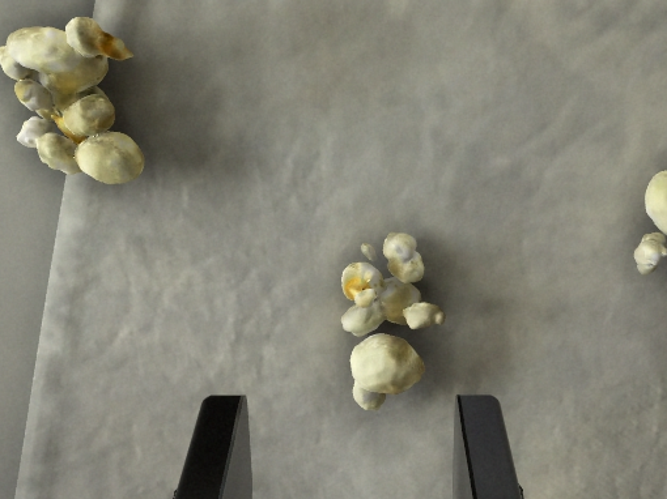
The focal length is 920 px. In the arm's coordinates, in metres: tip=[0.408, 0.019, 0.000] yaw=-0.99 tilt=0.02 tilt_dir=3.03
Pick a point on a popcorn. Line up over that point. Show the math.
Popcorn: pixel (88, 51)
Spot straight below the gripper: (361, 307)
Error right in the image ~ -0.049 m
Error up in the image ~ 0.055 m
Image right, in the arm's axes = (cos(yaw), sin(yaw)) = (cos(-0.99), sin(-0.99)) = (0.549, -0.836)
Image up, in the arm's axes = (-sin(yaw), cos(yaw)) = (0.836, 0.549)
Move = error right * image right + error up * image up = -0.049 * (0.549, -0.836) + 0.055 * (0.836, 0.549) = (0.019, 0.071) m
Target = tip + move = (0.408, 0.019) + (0.019, 0.071) = (0.427, 0.090) m
Distance to move = sqrt(0.019**2 + 0.071**2) = 0.073 m
Lined up before the move (within 0.02 m)? 0.073 >= 0.02, so no
